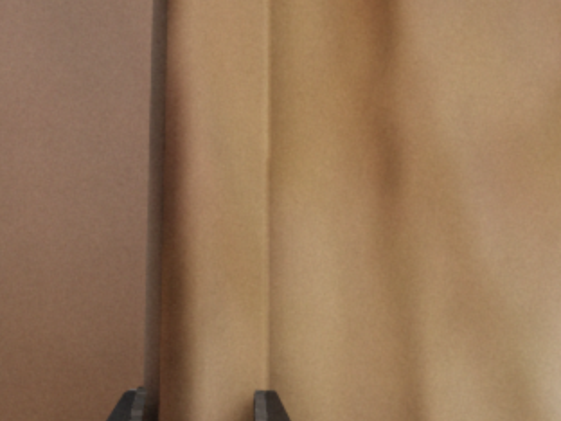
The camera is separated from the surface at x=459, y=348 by 12.1cm.
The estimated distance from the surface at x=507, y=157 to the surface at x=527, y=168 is 0.3cm.
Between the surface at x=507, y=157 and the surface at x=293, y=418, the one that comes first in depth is the surface at x=293, y=418.
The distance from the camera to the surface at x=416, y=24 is 12.8cm.
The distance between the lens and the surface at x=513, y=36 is 13.4cm.
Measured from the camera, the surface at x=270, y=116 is 11.6cm away.
